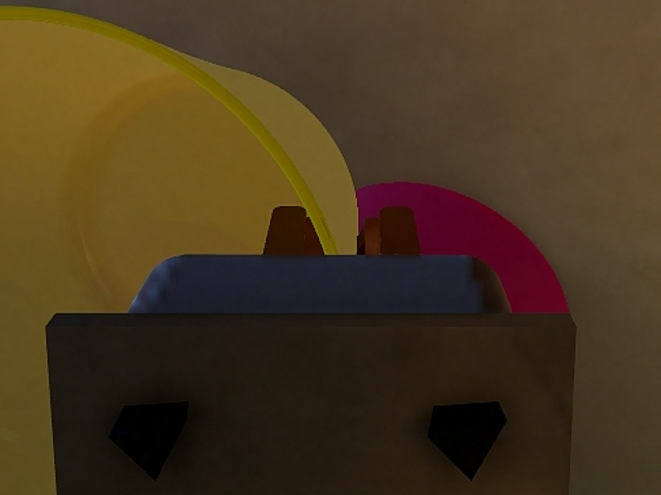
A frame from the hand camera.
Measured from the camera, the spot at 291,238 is 5.6 inches away.
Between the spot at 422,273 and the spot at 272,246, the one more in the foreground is the spot at 422,273.
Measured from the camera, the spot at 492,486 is 2.4 inches away.
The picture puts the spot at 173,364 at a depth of 2.3 inches.
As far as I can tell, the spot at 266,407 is 2.3 inches from the camera.
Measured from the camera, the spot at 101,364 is 2.3 inches away.
